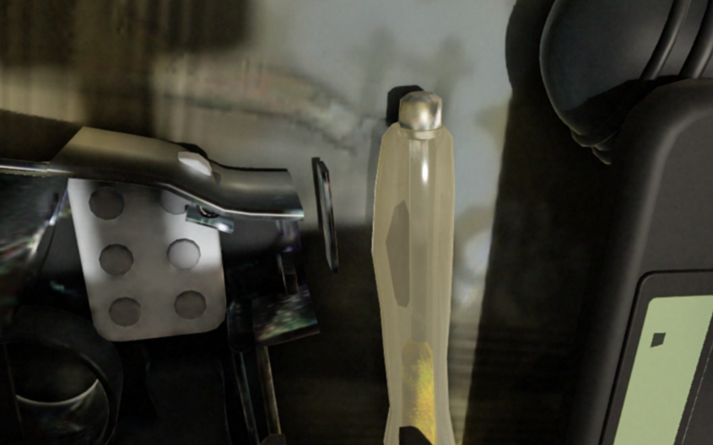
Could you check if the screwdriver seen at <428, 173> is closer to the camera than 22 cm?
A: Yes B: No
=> A
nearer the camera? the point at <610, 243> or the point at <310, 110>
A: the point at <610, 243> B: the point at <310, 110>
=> A
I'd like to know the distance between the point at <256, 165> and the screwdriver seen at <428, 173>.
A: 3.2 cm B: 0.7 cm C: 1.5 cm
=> A
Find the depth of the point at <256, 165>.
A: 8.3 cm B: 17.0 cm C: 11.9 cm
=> C
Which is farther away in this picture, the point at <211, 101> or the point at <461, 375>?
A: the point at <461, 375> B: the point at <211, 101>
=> A
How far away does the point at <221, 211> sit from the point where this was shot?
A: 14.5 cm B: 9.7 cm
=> B
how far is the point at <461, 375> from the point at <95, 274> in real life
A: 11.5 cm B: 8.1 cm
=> B
